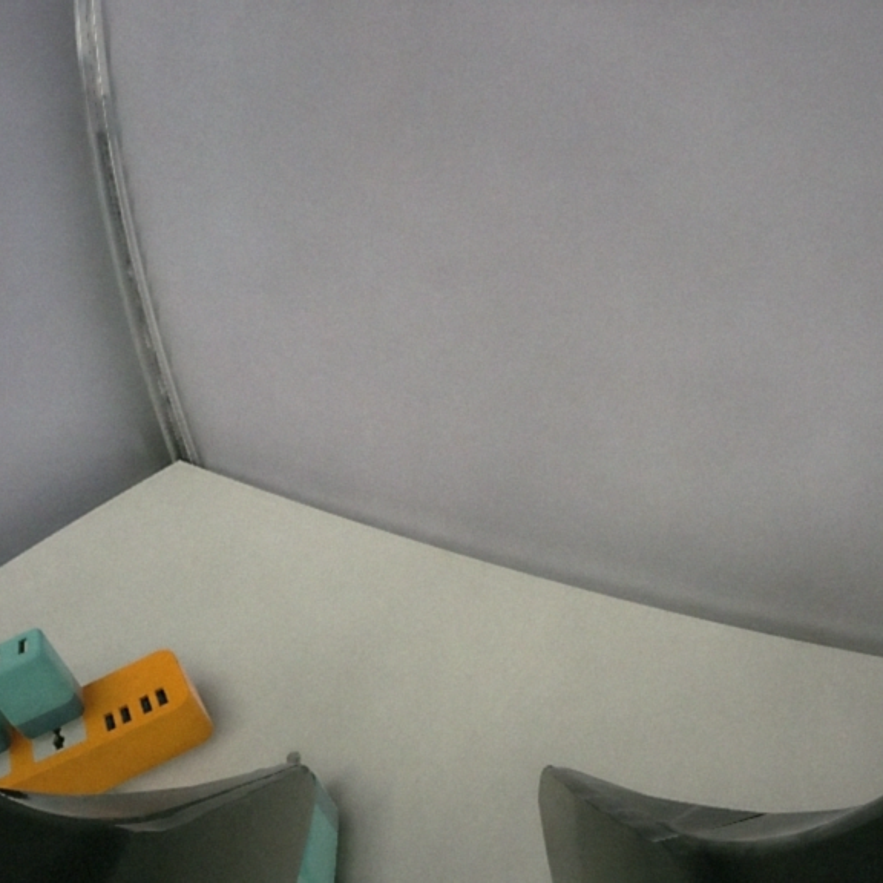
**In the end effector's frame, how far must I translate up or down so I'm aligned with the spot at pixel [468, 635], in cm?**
down: 9.8 cm

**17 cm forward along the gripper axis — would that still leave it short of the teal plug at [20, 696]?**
no

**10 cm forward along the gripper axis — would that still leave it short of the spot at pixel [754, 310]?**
yes

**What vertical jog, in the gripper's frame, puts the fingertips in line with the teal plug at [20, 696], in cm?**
down: 8.2 cm

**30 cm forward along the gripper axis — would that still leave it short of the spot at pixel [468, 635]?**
no

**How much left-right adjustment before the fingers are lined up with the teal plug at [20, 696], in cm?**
left: 19.8 cm

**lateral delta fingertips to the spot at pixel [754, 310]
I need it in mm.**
right: 152 mm

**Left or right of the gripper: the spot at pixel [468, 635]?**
right

